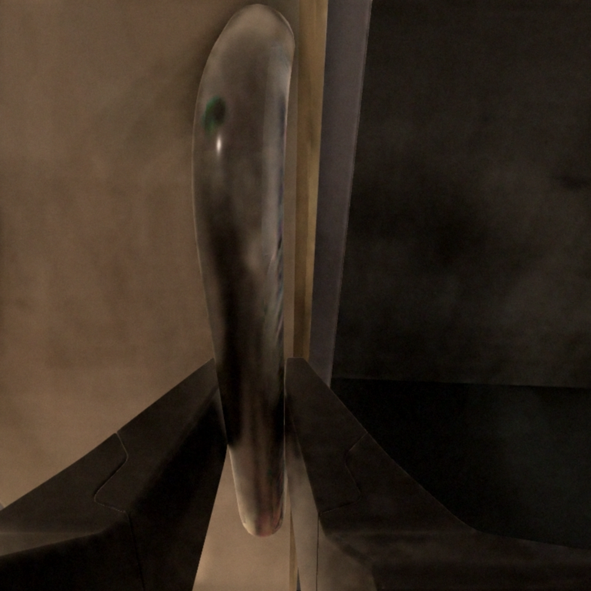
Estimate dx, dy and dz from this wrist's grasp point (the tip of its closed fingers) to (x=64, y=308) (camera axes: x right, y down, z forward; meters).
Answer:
(-0.051, -0.016, 0.017)

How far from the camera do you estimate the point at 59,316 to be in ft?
0.408

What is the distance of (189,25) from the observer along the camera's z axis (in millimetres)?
76

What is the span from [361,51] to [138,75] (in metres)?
0.046

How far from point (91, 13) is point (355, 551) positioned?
85 millimetres

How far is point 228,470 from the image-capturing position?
179 millimetres

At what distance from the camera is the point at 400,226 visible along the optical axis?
53.0 centimetres

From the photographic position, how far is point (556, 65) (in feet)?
1.341

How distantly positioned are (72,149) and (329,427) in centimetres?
7.2

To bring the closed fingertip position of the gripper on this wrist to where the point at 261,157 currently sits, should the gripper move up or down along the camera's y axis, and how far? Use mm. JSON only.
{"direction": "up", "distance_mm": 35}

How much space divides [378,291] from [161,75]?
534mm

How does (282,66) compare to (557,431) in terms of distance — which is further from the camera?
(557,431)

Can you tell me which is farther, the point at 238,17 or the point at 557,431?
the point at 557,431

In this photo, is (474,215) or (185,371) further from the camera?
(474,215)

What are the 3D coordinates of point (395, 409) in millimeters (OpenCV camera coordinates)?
(148, 169, 690)

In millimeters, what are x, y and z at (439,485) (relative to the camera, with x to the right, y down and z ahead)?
(188, 248, 604)

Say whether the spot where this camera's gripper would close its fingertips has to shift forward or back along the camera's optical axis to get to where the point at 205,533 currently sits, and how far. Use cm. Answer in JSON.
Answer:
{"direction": "back", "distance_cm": 2.2}

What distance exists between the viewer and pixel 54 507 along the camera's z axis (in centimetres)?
5.4

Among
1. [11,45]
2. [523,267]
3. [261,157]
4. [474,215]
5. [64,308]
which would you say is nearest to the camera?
[261,157]

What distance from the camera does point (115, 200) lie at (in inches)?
3.90

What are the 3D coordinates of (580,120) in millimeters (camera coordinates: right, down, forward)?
(271, -166, 441)

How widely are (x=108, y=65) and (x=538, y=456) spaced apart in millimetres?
715

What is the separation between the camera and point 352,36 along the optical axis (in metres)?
0.095

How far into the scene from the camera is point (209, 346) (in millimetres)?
130

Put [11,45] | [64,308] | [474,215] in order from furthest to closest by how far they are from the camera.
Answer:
[474,215] > [64,308] > [11,45]

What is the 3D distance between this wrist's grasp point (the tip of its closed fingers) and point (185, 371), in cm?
4.0

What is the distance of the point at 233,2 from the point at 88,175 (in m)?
0.045
